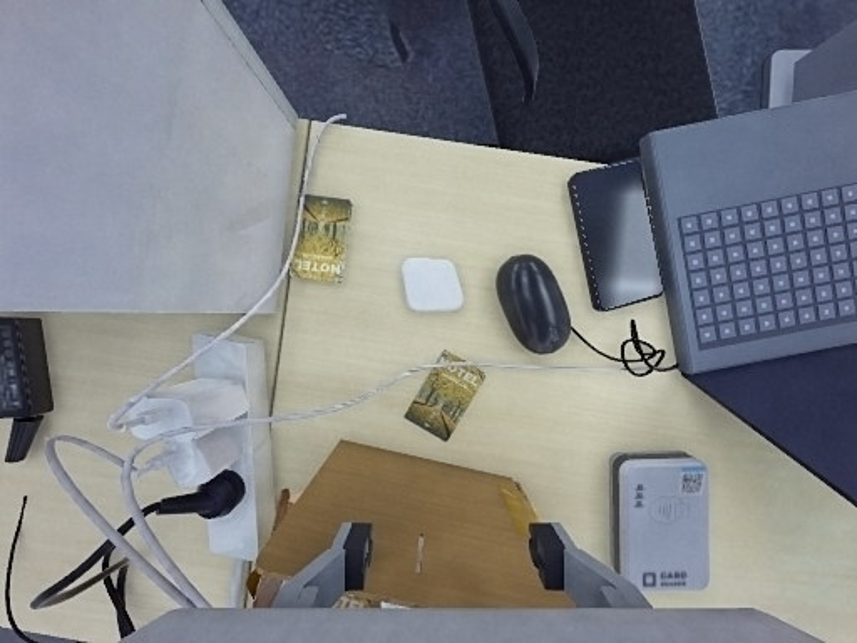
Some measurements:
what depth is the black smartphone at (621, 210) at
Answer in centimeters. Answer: 25.3 cm
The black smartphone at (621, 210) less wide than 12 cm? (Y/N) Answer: Y
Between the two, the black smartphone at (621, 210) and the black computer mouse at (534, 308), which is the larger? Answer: The black smartphone
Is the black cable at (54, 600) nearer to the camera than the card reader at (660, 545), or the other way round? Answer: The black cable
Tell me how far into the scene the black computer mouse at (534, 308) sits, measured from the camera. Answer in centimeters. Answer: 23.4 cm
